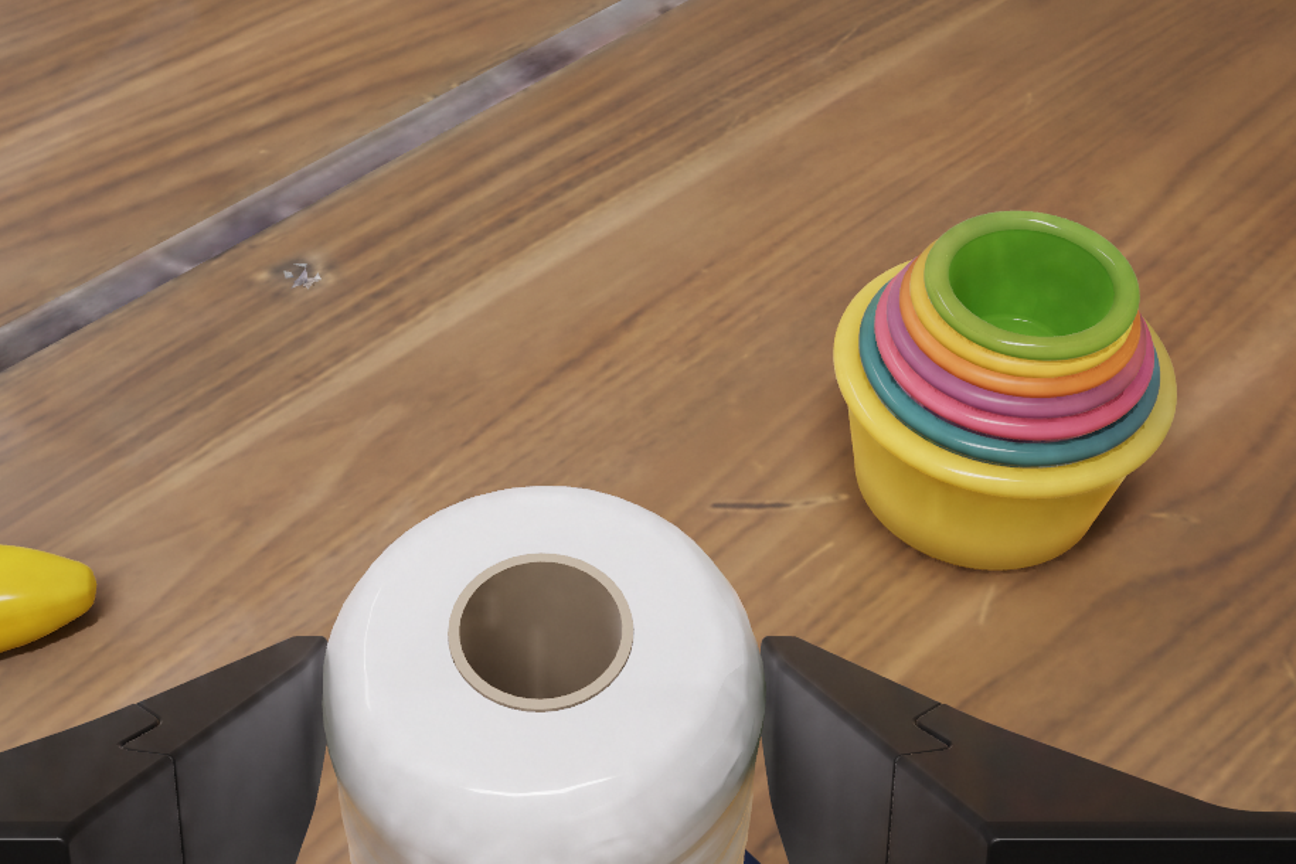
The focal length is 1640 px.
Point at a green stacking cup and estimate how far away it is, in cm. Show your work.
Location: (1040, 258)
Edges: (925, 268), (1138, 303)
Apparent size = sqrt((1138 - 925)^2 + (303 - 268)^2) = 216 px
Real size ≈ 5.1 cm
Distance = focal length * real size / apparent size = 1640 * 5.1 / 216 = 38.7 cm
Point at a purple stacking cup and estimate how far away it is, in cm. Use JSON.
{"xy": [989, 398], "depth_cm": 39.2}
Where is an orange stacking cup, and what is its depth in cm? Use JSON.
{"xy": [1111, 370], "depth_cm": 39.3}
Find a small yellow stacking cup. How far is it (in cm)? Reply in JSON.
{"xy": [922, 302], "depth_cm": 40.4}
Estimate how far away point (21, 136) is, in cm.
57.3
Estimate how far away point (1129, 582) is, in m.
0.43
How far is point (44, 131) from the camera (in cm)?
57.5
